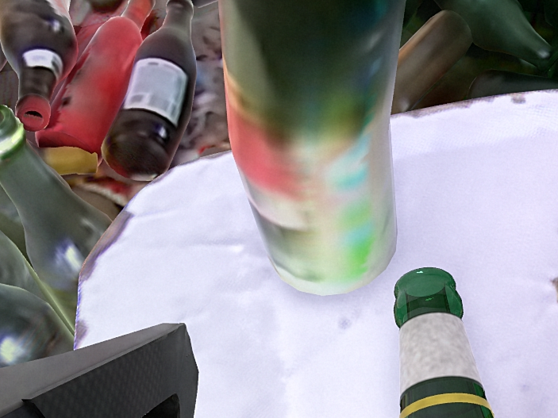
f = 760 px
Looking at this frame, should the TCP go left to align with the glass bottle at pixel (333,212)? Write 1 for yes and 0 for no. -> 1
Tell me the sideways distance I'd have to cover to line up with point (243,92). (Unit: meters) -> 0.045m to the left
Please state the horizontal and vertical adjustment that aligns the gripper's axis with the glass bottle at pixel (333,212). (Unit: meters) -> 0.015m to the left, 0.038m down
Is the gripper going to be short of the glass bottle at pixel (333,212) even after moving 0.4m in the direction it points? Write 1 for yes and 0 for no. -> 0
